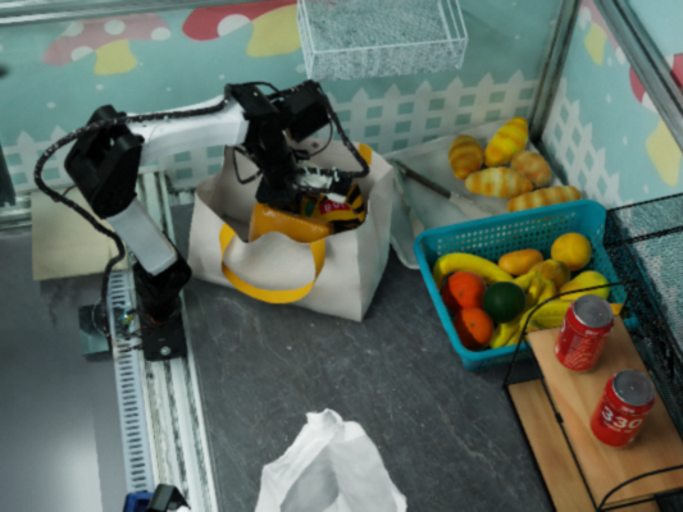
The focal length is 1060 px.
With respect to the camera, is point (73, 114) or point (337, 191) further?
point (73, 114)

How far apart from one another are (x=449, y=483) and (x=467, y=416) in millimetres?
121

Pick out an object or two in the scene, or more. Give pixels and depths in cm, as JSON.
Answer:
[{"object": "black wire shelf", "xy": [556, 443], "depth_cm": 164.5}, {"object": "white wire mesh basket", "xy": [370, 73], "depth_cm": 168.5}, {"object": "black wire mesh basket", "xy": [672, 362], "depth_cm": 132.2}, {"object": "yellow striped bread", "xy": [510, 145], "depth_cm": 199.1}, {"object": "orange mango", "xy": [508, 263], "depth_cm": 182.0}]

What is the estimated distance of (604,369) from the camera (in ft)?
5.096

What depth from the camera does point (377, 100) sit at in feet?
6.414

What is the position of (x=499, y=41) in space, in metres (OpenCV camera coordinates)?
(0.282, -0.384, 1.903)

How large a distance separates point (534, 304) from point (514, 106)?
0.460m

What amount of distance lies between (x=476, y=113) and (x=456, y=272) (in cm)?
38.8

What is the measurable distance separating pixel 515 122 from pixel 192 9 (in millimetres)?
668

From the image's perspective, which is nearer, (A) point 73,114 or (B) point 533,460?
(B) point 533,460

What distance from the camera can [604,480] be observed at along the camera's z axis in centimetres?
144.5

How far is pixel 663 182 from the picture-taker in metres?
1.667

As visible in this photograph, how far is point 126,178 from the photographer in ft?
4.705

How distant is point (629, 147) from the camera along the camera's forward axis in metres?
1.759

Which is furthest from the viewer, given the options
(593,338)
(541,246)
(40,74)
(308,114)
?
(541,246)

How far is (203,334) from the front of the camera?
1757 mm

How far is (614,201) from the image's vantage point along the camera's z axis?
6.055 ft

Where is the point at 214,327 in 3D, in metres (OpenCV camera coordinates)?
(-0.211, 0.118, 1.767)
